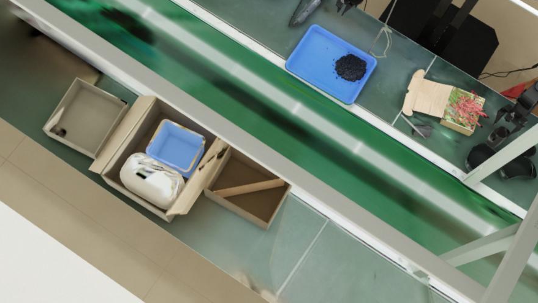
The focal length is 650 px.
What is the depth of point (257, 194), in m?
2.609
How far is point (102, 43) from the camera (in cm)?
162.9
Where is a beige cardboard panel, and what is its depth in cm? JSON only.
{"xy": [436, 92], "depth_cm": 276.9}
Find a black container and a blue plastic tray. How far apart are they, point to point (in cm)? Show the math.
Black container: pixel (493, 140), depth: about 264.0 cm
Blue plastic tray: pixel (315, 61), depth: about 281.1 cm
Difference in the image plane: about 79.3 cm
Depth difference = 281.1 - 264.0 = 17.1 cm
Straight-line distance = sqrt(difference in the image plane^2 + depth difference^2) = sqrt(79.3^2 + 17.1^2) = 81.1 cm
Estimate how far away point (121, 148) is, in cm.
248.4
